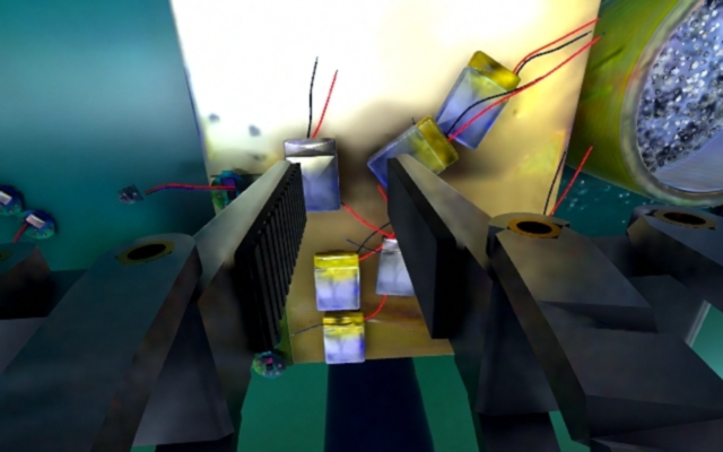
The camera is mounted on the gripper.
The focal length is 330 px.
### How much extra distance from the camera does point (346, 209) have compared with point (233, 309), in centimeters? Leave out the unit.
9.1

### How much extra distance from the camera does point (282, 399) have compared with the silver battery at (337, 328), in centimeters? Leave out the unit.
112.9

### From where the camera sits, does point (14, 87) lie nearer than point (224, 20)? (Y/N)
N.

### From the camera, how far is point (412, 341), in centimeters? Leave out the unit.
17.1

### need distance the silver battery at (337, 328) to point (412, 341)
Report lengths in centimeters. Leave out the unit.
4.2

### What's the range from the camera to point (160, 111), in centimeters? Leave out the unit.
15.9

